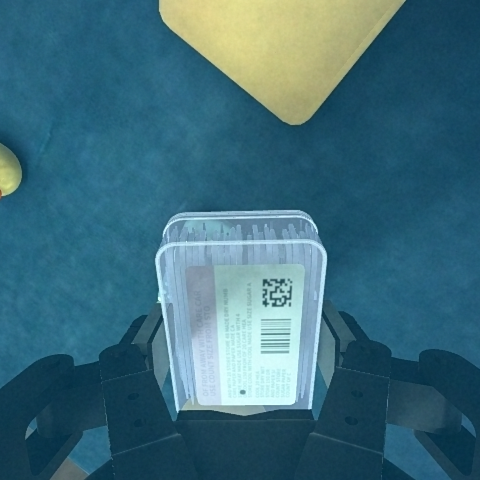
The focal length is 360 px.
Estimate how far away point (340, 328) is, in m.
0.121
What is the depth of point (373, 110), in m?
0.150
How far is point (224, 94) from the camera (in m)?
0.167
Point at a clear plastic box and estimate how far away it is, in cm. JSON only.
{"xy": [268, 293], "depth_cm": 12.7}
